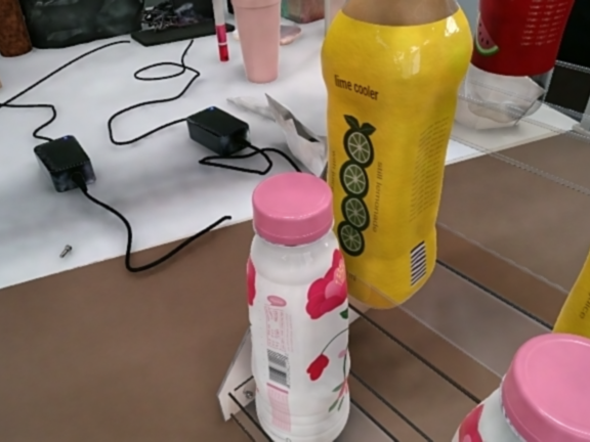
What's the length of the vector from the white bottle near x=303, y=349 to the pink tumbler near x=264, y=15?
Answer:
0.630 m
Checking: how far is the pink tumbler near x=264, y=15 from my camera right now?
Answer:
0.773 m
What depth does the camera see the surface at x=491, y=42 at?
Answer:
0.287 m
